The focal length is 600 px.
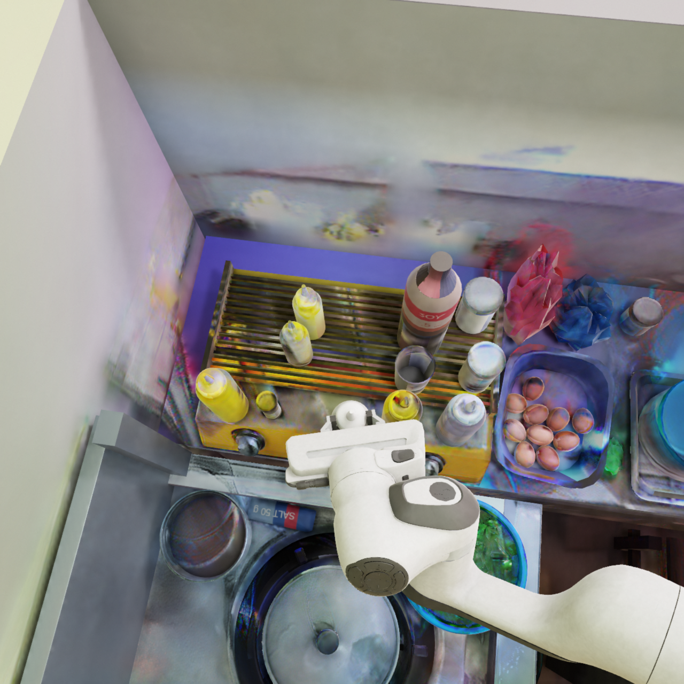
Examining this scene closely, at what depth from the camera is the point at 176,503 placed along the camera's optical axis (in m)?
1.18

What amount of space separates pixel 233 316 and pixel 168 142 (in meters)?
0.34

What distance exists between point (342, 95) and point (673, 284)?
33.43 inches

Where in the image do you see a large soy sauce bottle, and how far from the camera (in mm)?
(427, 314), 929 mm

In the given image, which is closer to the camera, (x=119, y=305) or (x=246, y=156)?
(x=119, y=305)

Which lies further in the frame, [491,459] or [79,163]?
[491,459]

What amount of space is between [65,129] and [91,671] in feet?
2.77

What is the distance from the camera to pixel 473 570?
778 mm

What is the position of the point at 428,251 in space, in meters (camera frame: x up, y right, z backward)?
(0.197, 0.190, -1.318)

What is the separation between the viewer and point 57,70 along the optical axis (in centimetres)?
75.6

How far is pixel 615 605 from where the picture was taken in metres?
0.61

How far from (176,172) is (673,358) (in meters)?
1.09

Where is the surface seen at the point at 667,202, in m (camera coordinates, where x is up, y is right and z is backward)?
(0.239, 0.558, -1.031)

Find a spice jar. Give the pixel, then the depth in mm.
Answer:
(476, 307), 1050 mm

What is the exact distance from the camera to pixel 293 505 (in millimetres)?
1269

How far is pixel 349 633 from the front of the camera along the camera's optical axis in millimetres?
1065

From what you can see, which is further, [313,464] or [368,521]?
[313,464]

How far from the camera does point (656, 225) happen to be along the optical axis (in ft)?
3.60

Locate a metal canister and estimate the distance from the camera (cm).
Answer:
[198,541], 119.5 cm

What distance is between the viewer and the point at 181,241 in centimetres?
126.4
